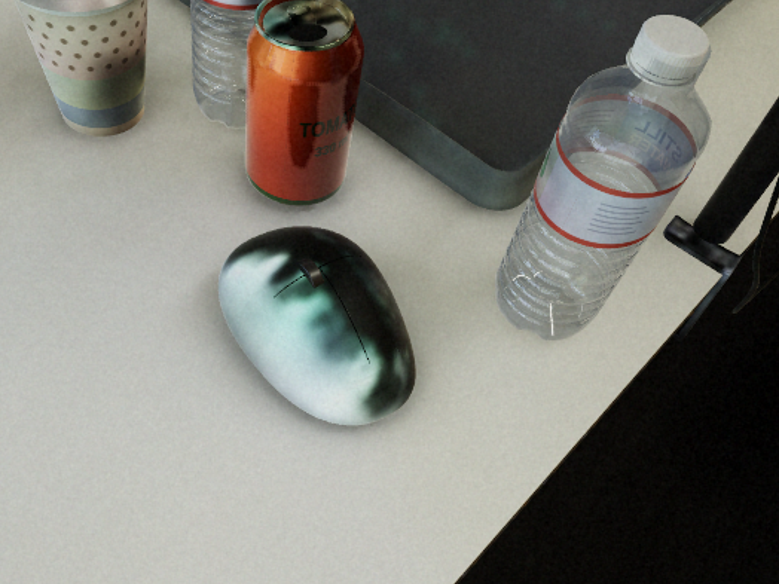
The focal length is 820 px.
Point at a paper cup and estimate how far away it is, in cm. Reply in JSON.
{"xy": [97, 72], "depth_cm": 51.4}
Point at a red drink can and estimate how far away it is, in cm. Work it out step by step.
Pixel: (283, 70)
Edge pixels: (245, 96), (356, 99)
Size in the image = √((356 − 245)² + (99 − 96)²) = 111 px
Actual size ≈ 6.6 cm
Depth = focal length × actual size / size in the image = 820 × 6.6 / 111 = 48.8 cm
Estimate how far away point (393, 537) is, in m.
0.424
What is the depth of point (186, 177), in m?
0.551
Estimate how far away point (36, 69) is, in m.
0.598
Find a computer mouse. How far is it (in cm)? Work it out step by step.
Pixel: (292, 333)
Edge pixels: (271, 230), (367, 423)
Size in the image = √((367 − 271)² + (423 − 230)²) = 216 px
Actual size ≈ 12.0 cm
Depth = focal length × actual size / size in the image = 820 × 12.0 / 216 = 45.6 cm
